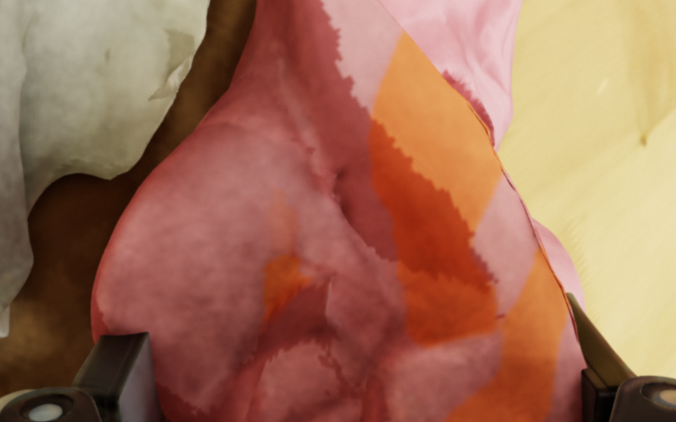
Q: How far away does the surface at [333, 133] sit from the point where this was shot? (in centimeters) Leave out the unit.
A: 13
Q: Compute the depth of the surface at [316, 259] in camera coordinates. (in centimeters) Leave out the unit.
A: 13
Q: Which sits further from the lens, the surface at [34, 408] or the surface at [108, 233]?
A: surface at [108, 233]
